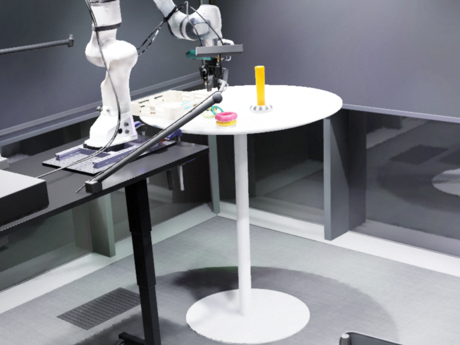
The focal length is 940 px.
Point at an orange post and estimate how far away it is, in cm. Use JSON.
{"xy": [259, 69], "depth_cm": 408.9}
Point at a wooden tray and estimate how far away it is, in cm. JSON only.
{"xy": [170, 108], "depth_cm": 410.7}
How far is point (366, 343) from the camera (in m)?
2.667
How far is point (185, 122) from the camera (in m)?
3.303
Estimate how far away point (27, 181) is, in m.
3.251
